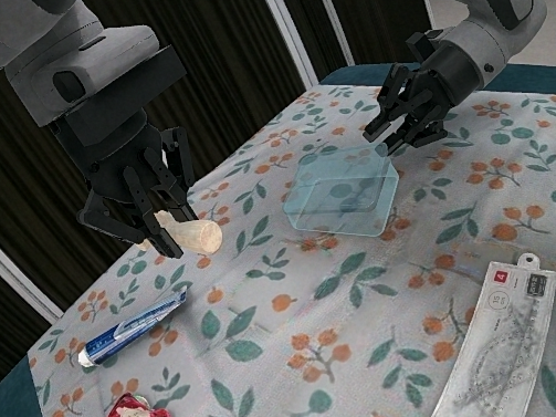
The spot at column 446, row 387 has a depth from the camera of 0.263 m.
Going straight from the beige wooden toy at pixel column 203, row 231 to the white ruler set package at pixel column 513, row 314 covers 0.294 m.
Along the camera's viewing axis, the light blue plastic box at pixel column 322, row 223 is 0.475 m out.
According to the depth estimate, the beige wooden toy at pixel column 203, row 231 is 0.313 m from the camera.
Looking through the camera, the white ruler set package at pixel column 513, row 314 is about 0.282 m away.
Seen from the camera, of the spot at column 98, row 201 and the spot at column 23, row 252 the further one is the spot at column 23, row 252.
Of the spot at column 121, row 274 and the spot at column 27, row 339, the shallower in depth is the spot at column 121, row 274.
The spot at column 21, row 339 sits 0.798 m from the camera.
